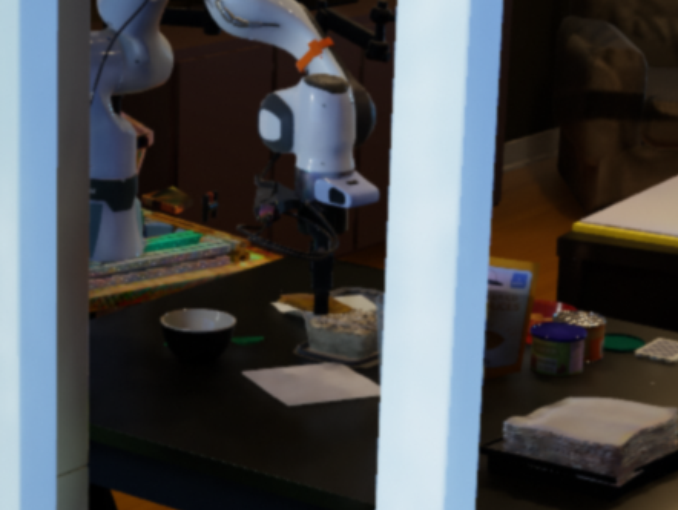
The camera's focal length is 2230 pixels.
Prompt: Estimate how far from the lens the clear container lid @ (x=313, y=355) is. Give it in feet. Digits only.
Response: 11.3

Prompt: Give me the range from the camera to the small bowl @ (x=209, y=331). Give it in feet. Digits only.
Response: 11.0

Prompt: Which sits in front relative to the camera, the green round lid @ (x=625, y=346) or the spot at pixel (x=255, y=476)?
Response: spot at pixel (x=255, y=476)

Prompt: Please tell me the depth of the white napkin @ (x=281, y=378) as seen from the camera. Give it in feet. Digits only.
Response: 10.9

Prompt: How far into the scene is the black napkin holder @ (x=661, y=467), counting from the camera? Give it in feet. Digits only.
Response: 9.8

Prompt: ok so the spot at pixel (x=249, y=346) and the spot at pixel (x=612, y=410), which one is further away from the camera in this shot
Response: spot at pixel (x=249, y=346)

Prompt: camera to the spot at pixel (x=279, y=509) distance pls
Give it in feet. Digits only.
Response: 9.8

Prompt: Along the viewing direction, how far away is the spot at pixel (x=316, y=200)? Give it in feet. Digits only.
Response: 10.7

